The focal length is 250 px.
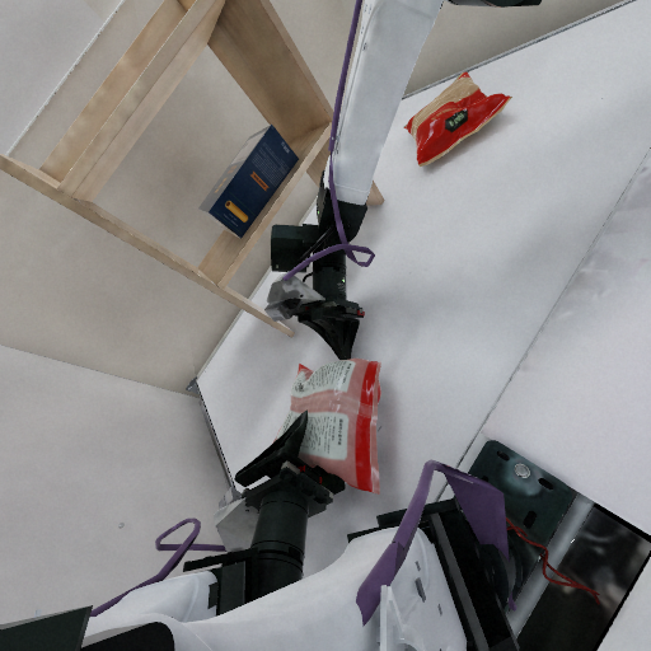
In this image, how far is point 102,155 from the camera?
0.32 meters

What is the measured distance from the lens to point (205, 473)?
556mm

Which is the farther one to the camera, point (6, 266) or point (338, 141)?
point (6, 266)

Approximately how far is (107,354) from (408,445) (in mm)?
770

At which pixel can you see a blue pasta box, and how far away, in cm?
[244,196], 46.0 cm

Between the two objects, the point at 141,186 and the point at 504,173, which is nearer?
the point at 504,173

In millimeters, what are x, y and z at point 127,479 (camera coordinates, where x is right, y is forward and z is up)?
(-347, 436, -271)

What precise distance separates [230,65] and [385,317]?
22.68 inches

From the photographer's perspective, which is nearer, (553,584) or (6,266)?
(553,584)

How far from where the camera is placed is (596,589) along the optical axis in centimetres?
20.2

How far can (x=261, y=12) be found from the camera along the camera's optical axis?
360mm

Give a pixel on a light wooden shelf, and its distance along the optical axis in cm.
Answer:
(173, 47), 31.9 cm

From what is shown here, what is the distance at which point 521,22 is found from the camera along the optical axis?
54.2 cm

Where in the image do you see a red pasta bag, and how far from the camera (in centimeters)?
(337, 426), 30.9 centimeters

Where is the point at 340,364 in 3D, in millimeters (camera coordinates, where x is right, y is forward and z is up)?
(21, 360, -56)

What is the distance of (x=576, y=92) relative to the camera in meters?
0.41

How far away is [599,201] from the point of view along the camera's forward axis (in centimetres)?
31.6

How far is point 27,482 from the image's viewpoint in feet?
1.14

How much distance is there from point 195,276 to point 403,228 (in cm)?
41.3

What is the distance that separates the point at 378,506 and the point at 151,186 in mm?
800
